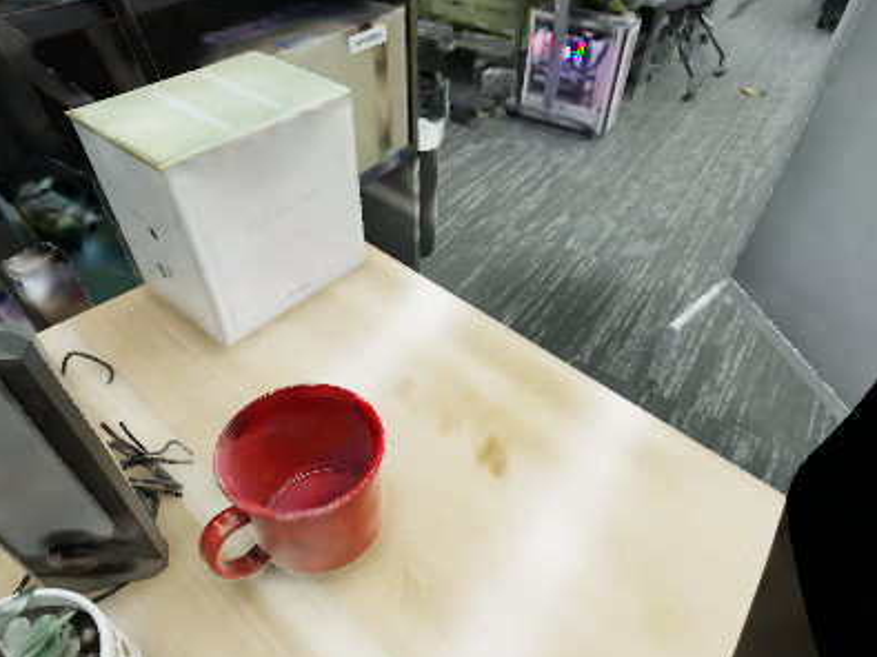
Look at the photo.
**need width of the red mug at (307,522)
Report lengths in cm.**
approx. 8.5 cm

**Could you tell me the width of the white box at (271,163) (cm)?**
approx. 19.8 cm

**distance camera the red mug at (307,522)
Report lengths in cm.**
approx. 27.8 cm

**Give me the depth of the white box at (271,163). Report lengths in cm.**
approx. 39.6 cm

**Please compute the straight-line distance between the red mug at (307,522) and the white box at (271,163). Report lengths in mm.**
approx. 266 mm

